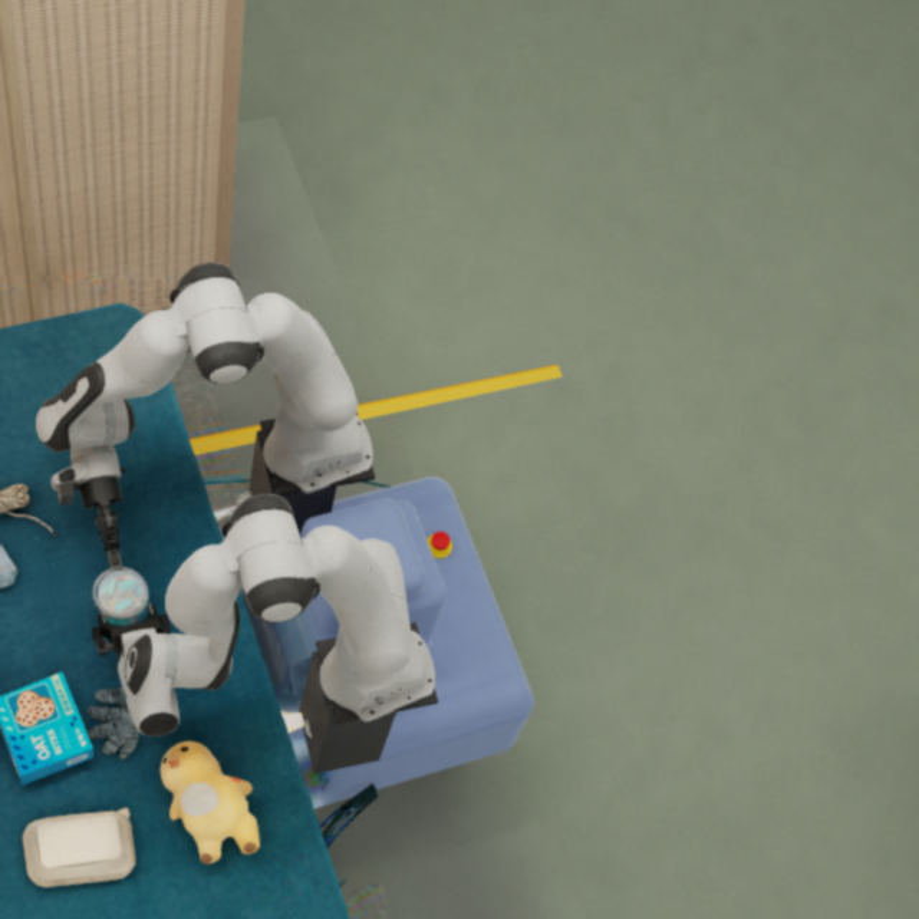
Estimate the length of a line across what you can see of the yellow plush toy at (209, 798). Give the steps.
Physical size ~ 19.4 cm
Edge pixels: (197, 742), (221, 847)
Size in pixels = sqrt((221 - 197)**2 + (847 - 742)**2) = 108 px
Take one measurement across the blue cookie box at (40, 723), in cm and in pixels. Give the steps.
Physical size ~ 16.9 cm
Edge pixels: (25, 686), (59, 771)
Size in pixels = sqrt((59 - 25)**2 + (771 - 686)**2) = 92 px
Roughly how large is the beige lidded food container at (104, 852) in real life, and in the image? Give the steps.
Physical size ~ 18.3 cm
Edge pixels: (27, 853), (130, 843)
Size in pixels = sqrt((130 - 27)**2 + (853 - 843)**2) = 103 px
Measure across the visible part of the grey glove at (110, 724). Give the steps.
Physical size ~ 14.2 cm
Edge pixels: (98, 690), (122, 759)
Size in pixels = sqrt((122 - 98)**2 + (759 - 690)**2) = 73 px
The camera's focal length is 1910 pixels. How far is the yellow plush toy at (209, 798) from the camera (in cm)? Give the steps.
Distance from the camera = focal length * physical size / size in pixels = 1910 * 19.4 / 108 = 343.1 cm
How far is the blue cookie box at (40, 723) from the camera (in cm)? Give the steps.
Distance from the camera = focal length * physical size / size in pixels = 1910 * 16.9 / 92 = 350.9 cm
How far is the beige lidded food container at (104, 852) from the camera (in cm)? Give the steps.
Distance from the camera = focal length * physical size / size in pixels = 1910 * 18.3 / 103 = 339.3 cm
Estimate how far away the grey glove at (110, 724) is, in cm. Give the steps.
Distance from the camera = focal length * physical size / size in pixels = 1910 * 14.2 / 73 = 371.5 cm
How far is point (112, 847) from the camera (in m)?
3.42
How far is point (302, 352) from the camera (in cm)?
344.0
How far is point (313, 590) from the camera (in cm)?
313.2
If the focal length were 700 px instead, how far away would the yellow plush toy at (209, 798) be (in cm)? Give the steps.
Distance from the camera = focal length * physical size / size in pixels = 700 * 19.4 / 108 = 125.7 cm
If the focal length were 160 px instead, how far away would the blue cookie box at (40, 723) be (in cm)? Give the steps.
Distance from the camera = focal length * physical size / size in pixels = 160 * 16.9 / 92 = 29.4 cm
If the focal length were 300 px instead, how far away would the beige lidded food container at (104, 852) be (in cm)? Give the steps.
Distance from the camera = focal length * physical size / size in pixels = 300 * 18.3 / 103 = 53.3 cm
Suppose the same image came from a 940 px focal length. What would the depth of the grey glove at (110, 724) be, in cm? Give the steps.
Distance from the camera = focal length * physical size / size in pixels = 940 * 14.2 / 73 = 182.8 cm
